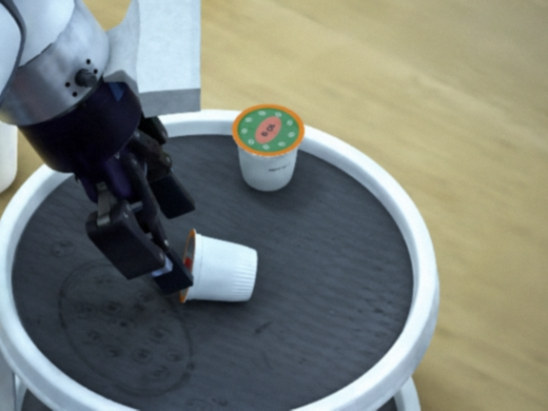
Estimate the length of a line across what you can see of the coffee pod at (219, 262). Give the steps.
Real span ≈ 4.0 cm
Edge pixels: (216, 300), (222, 240)
Apparent span = sqrt((222 - 216)^2 + (300 - 240)^2) = 60 px
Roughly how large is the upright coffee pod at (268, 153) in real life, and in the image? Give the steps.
Real span ≈ 6.0 cm
Edge pixels: (268, 104), (268, 191)
Apparent span = 191 - 104 = 87 px
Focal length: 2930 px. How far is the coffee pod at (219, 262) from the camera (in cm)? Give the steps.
Distance = focal length * real span / apparent span = 2930 * 4.0 / 60 = 195.3 cm
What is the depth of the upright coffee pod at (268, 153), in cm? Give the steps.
Distance = focal length * real span / apparent span = 2930 * 6.0 / 87 = 202.1 cm
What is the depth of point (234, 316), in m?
1.962
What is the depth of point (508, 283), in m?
2.226
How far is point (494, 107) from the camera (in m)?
2.363
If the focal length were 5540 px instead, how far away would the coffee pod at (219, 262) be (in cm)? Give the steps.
Distance = focal length * real span / apparent span = 5540 * 4.0 / 60 = 369.3 cm
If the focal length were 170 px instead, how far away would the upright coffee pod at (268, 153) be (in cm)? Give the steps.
Distance = focal length * real span / apparent span = 170 * 6.0 / 87 = 11.7 cm
